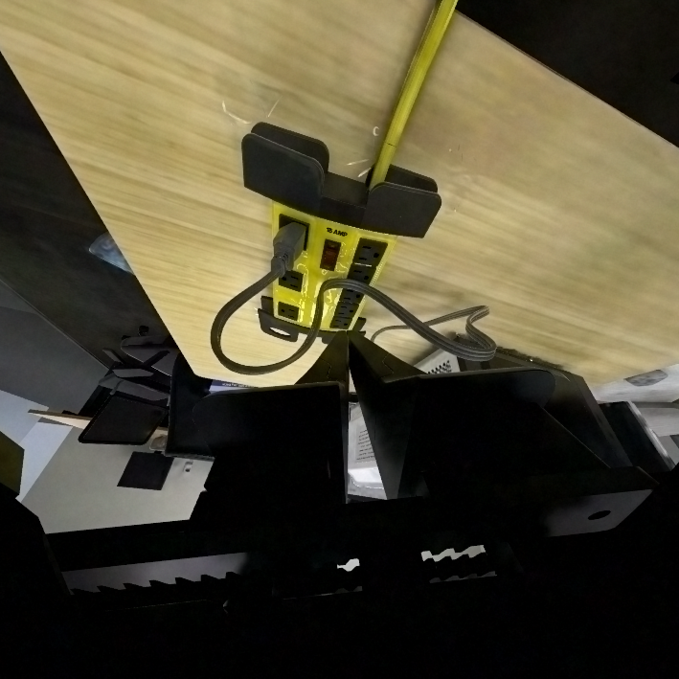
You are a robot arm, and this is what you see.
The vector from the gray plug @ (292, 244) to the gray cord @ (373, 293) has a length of 90 mm.
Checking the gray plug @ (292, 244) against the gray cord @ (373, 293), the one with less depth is the gray plug.
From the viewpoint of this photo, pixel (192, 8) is 138 mm away.
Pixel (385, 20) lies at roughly 138 mm from the camera.
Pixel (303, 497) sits 42 mm from the camera.
